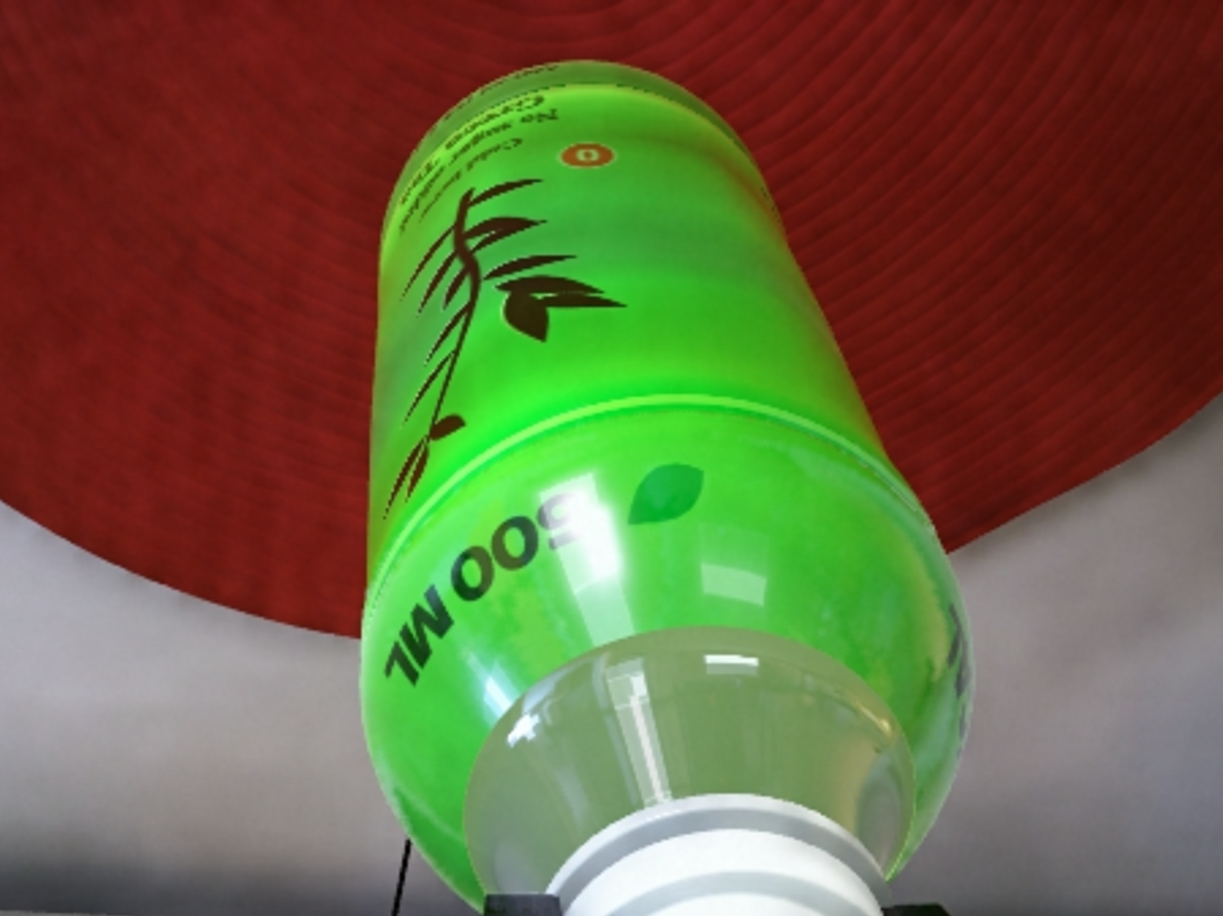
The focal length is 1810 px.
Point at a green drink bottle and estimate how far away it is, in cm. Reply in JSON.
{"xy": [694, 626], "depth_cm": 17.0}
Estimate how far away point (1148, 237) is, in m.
0.373
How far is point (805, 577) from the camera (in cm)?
17.3
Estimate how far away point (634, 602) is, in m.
0.171
